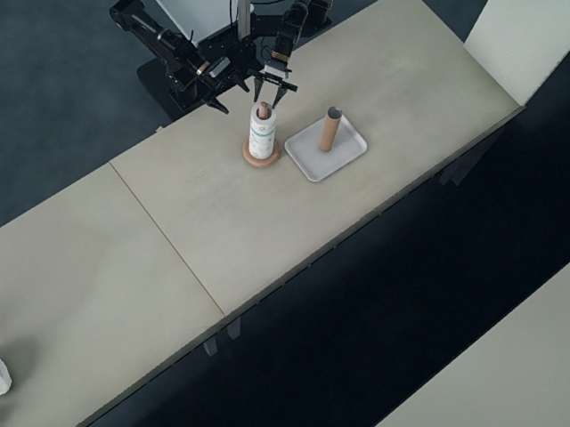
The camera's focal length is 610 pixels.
Give the depth of point (231,299) relative to the camera. Answer in a sentence. From where the picture was taken, point (231,299) is about 1.99 metres away.
what's the real distance the wooden paper towel holder near (248,156) to the white paper towel roll near (261,138)
Answer in a sentence. Measured in 3D, the distance from the wooden paper towel holder near (248,156) to the white paper towel roll near (261,138) is 0.16 metres.
How far off is the white tray near (305,153) from whoever took this picture? Answer in a sentence. The estimated depth of the white tray near (305,153) from the camera is 2.20 metres.
So how far away from us is point (459,235) in this picture? Answer in a sentence. Point (459,235) is at a depth of 2.94 metres.
